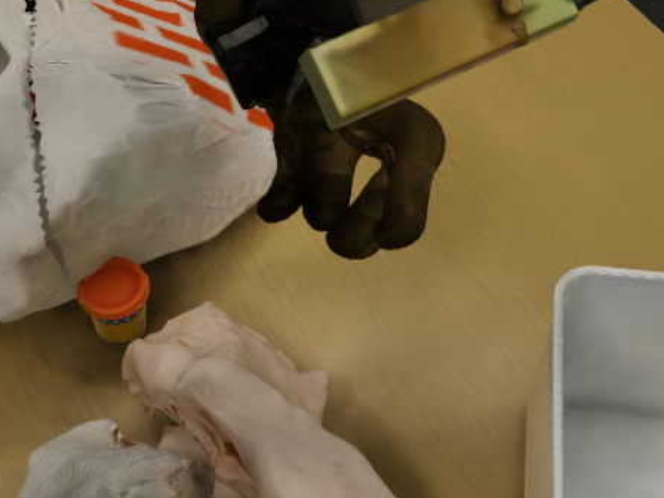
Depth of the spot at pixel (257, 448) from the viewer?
60.8cm.
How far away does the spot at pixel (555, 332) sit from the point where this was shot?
59.8cm.
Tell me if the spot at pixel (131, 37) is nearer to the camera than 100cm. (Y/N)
Y.
